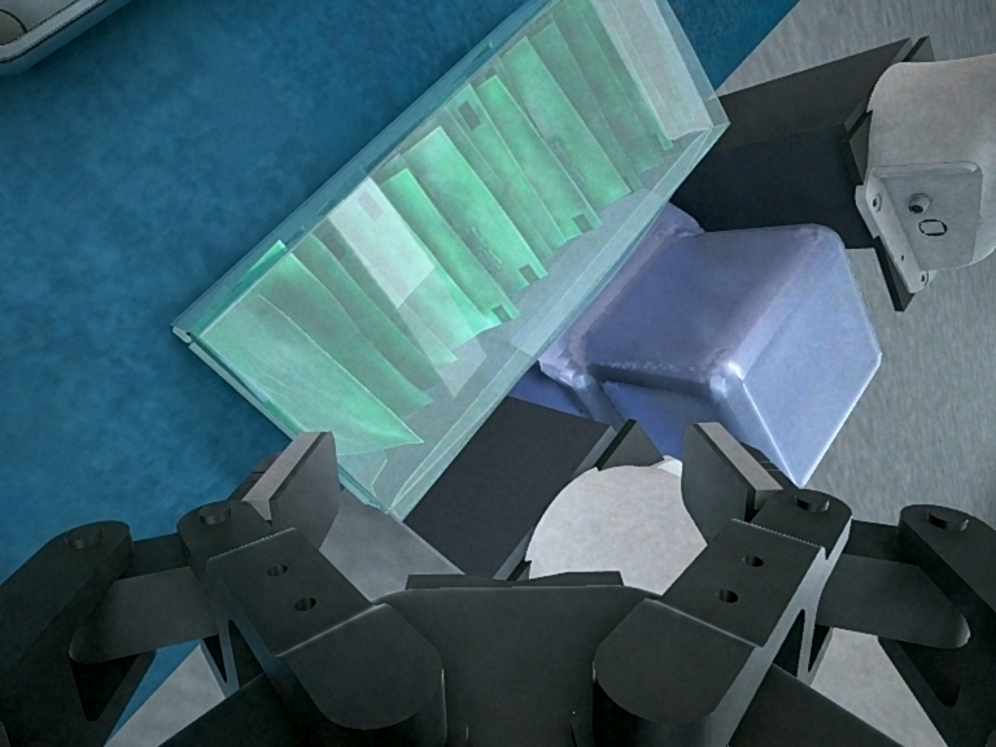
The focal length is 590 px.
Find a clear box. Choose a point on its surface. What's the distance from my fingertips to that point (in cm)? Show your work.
Where the fingertips would meet: at (509, 453), depth ≈ 15.2 cm
Clear box: at (370, 339), depth ≈ 20.2 cm
Forward = object depth - fingertip depth = 20.2 - 15.2 = 5.0 cm
Right of the fingertips ≈ -4.7 cm
Down from the fingertips ≈ -3.2 cm
Straight-line distance = √(forward² + right² + down²) = √(5.0² + (-4.7)² + (-3.2)²) = 7.6 cm
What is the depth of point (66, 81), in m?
0.229
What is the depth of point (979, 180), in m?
0.488
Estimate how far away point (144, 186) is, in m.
0.247
